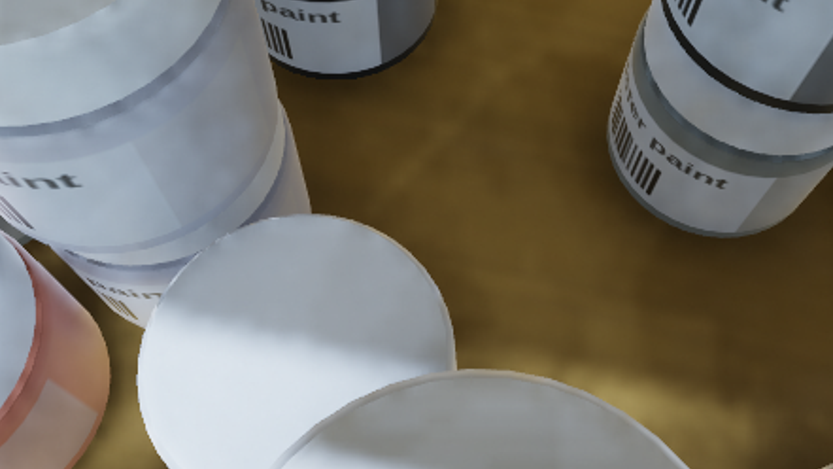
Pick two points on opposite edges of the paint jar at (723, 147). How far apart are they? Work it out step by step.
Real size ~ 4.4 cm
Endpoints: (616, 94), (810, 191)
Size in pixels = sqrt((810 - 616)**2 + (191 - 94)**2) = 217 px
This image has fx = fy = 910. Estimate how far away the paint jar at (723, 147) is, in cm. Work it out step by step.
Depth = focal length * real size / size in pixels = 910 * 4.4 / 217 = 18.5 cm
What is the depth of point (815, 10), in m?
0.130
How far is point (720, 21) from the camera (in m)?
0.144
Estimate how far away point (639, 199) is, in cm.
20.1
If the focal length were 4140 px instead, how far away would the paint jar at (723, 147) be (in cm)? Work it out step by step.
Depth = focal length * real size / size in pixels = 4140 * 4.4 / 217 = 83.9 cm
